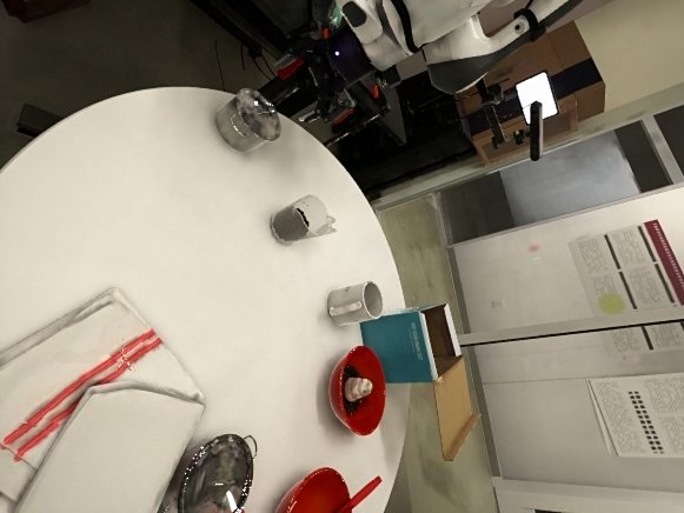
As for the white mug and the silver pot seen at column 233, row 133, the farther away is the white mug.
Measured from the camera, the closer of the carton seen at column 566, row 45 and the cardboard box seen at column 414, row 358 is the cardboard box.
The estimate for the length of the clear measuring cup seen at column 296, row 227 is 4.4 inches.
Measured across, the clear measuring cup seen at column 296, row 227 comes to 2.9 inches.
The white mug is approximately 3.1 inches in width.
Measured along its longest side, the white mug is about 4.9 inches.
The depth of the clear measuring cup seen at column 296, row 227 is 23.4 inches.
